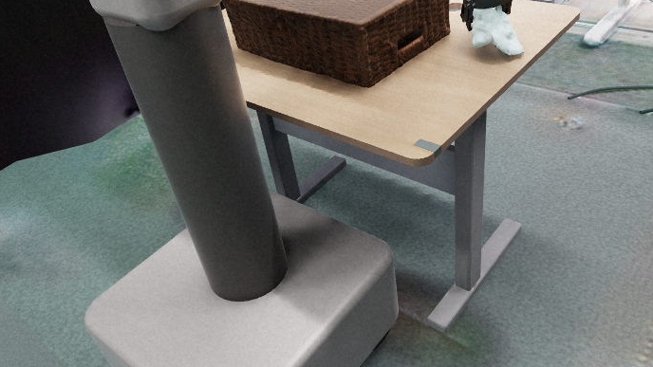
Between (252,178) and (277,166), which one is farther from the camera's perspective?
(277,166)

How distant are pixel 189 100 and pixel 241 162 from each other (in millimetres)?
154

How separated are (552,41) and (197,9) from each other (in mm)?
670

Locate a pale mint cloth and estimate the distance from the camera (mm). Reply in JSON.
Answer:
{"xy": [494, 19], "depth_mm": 1007}

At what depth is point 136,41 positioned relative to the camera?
0.766 metres

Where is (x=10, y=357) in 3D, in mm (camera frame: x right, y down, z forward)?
(-802, 444, 1410)

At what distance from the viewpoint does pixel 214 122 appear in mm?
863

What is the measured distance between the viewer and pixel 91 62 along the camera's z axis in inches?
82.42

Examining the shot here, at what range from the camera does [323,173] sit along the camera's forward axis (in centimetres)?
176.3

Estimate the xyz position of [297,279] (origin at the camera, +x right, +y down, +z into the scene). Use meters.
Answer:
(-0.059, 0.195, 1.133)

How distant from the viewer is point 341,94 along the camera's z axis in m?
0.992

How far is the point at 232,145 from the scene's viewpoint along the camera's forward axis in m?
0.904

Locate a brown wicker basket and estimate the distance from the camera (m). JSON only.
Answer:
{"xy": [360, 9], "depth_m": 0.963}

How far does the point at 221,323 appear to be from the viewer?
3.515 feet

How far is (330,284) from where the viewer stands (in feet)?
3.639

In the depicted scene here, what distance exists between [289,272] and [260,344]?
0.176 metres

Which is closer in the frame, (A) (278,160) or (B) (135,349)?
(B) (135,349)

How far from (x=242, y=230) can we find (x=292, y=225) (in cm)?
27.3

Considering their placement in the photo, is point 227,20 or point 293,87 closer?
point 293,87
